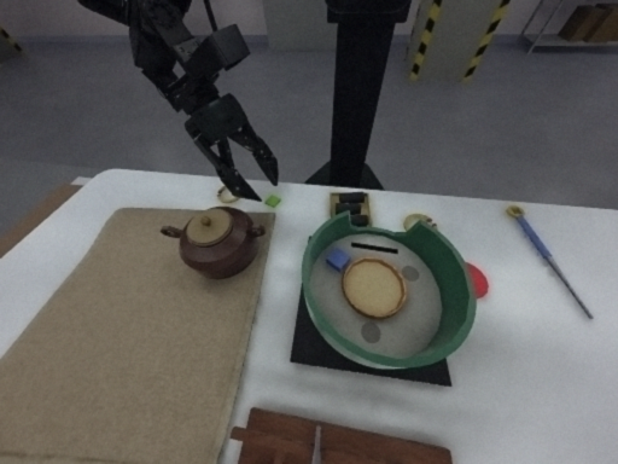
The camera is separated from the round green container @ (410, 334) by 227 mm.
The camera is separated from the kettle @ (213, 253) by 278 mm.
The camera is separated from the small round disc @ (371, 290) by 254 mm.
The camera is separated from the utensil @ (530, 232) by 345 mm.
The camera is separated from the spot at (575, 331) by 267 mm.
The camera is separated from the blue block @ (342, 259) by 271 mm.
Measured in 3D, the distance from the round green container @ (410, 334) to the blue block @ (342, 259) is 114 mm.
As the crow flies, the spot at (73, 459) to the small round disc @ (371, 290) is 368 mm.
